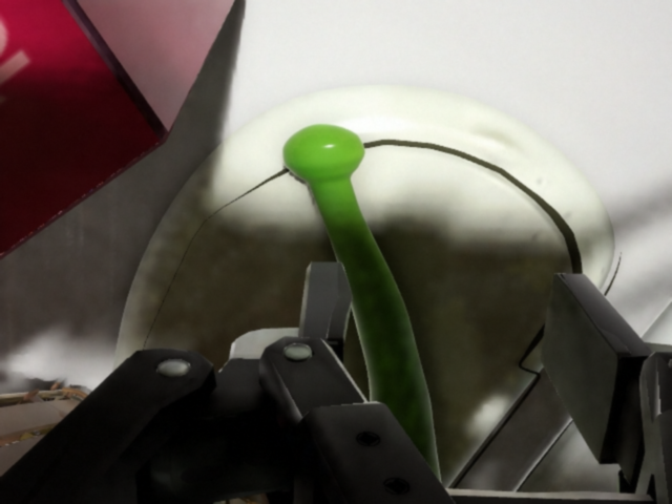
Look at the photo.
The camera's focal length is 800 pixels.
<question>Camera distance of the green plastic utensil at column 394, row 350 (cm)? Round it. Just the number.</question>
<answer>24</answer>
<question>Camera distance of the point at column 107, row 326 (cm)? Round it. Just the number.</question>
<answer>26</answer>
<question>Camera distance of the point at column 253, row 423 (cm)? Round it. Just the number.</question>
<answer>12</answer>
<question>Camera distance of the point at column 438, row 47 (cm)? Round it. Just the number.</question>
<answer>22</answer>
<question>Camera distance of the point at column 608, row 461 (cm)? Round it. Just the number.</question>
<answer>14</answer>
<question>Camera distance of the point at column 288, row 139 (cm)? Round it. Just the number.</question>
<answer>22</answer>
